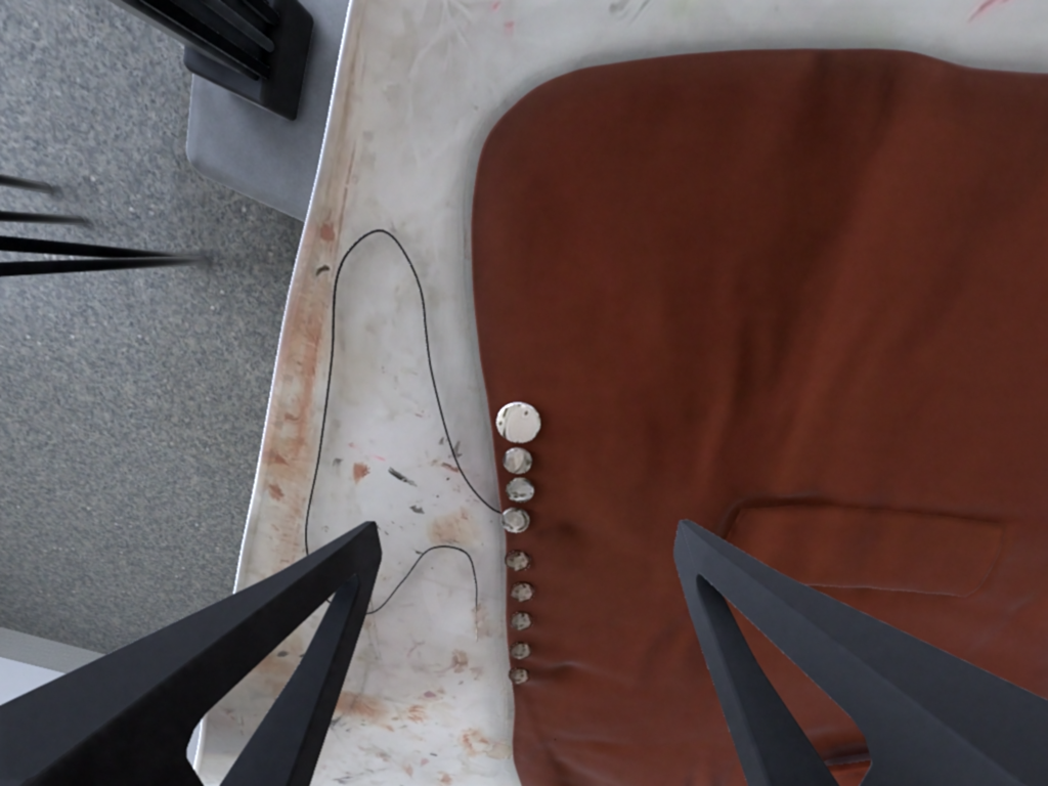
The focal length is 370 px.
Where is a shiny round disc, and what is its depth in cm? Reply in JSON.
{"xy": [514, 425], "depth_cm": 16.3}
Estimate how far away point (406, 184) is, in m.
0.14
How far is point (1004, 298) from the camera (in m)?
0.14
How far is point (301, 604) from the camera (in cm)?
7.6
